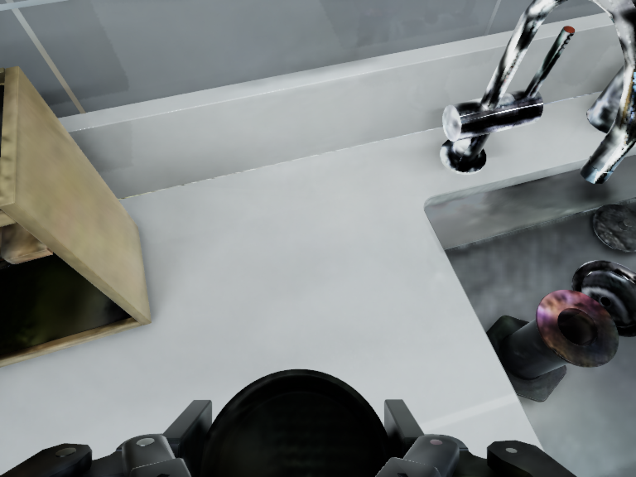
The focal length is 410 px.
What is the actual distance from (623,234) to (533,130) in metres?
0.255

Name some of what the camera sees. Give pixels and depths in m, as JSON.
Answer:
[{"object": "dark sink stopper", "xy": [618, 232], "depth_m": 0.613}]

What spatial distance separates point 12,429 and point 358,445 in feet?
1.093

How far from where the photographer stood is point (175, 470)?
90 millimetres

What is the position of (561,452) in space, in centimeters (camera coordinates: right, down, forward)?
(28.5, 25.1, 48.0)

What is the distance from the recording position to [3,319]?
0.369m

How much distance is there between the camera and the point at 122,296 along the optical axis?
12.78 inches

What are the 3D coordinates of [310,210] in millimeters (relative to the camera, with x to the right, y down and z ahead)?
(-9, -30, 445)

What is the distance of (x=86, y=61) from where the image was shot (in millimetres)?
333

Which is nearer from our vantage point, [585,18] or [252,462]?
[252,462]

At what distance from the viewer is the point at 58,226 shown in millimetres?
250

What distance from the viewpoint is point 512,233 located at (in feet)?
2.046

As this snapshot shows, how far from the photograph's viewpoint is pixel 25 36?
305mm

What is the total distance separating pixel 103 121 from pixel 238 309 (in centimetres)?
21.0

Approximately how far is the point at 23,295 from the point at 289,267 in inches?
9.80

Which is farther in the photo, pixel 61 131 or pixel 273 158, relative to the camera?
pixel 273 158

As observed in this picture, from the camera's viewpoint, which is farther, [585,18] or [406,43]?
[585,18]

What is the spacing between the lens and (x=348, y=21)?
1.214 feet
